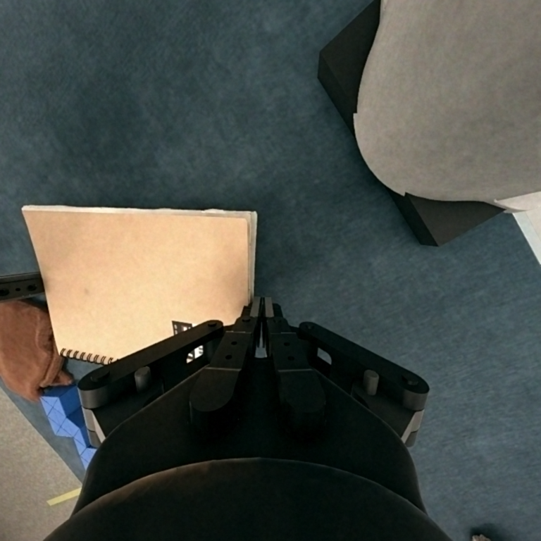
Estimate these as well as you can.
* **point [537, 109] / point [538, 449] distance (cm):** 32.5
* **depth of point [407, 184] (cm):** 14.0
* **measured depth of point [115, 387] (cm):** 6.7
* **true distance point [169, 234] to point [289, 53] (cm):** 18.4
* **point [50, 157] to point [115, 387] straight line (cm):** 30.6
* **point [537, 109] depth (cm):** 6.8
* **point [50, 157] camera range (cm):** 22.2
